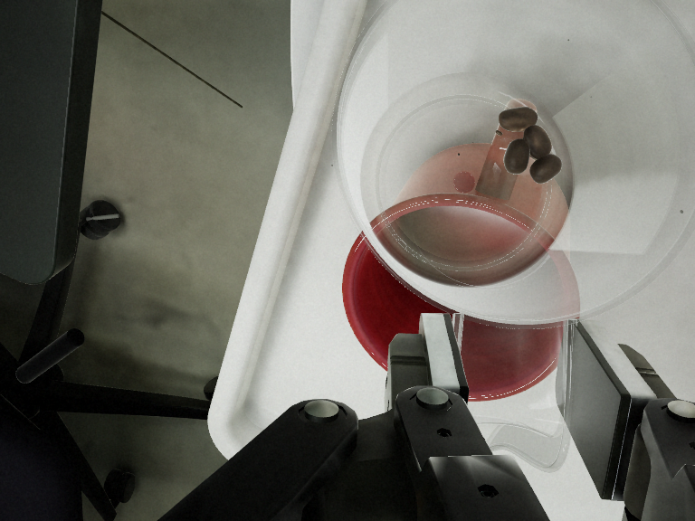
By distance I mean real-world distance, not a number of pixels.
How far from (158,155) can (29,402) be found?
1.692ft

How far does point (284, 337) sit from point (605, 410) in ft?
0.96

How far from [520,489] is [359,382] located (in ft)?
1.07

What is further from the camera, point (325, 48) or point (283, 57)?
point (283, 57)

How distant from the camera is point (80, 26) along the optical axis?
0.31m

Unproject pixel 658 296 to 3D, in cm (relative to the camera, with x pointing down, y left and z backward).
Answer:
(1.6, -14.3, -34.5)

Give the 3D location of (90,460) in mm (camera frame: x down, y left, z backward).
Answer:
(449, 577, -1675)

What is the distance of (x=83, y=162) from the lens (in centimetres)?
35.4

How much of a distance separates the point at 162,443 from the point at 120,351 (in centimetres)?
23.2

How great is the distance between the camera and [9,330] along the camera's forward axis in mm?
1560

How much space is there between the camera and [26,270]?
374mm

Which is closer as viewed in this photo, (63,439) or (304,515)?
(304,515)

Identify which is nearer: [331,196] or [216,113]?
[331,196]

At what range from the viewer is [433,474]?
0.10 meters

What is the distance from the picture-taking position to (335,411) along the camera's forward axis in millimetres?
118

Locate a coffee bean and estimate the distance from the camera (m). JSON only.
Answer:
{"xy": [518, 118], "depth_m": 0.235}

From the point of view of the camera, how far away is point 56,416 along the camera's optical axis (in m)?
1.43

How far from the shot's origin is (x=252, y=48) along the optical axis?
1.13 metres
